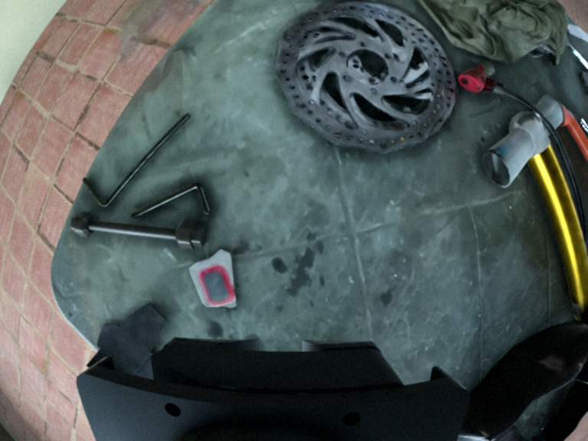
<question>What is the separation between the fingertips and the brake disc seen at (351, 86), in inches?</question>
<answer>7.8 in</answer>
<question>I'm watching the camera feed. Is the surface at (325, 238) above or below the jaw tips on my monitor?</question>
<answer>above</answer>
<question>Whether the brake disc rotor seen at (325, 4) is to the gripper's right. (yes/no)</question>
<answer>yes</answer>
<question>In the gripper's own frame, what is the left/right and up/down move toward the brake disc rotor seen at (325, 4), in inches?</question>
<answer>right: 1.5 in; up: 11.1 in</answer>
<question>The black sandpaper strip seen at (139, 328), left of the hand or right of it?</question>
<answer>left</answer>
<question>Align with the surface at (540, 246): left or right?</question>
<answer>right</answer>
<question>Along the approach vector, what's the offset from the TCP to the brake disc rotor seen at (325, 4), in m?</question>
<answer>0.042 m</answer>
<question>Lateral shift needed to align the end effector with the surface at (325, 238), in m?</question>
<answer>right: 0.031 m</answer>
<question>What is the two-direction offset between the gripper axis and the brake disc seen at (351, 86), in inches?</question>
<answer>right: 2.1 in; up: 7.3 in</answer>
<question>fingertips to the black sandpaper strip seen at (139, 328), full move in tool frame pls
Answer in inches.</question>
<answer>left: 4.9 in; down: 0.6 in; forward: 1.9 in</answer>
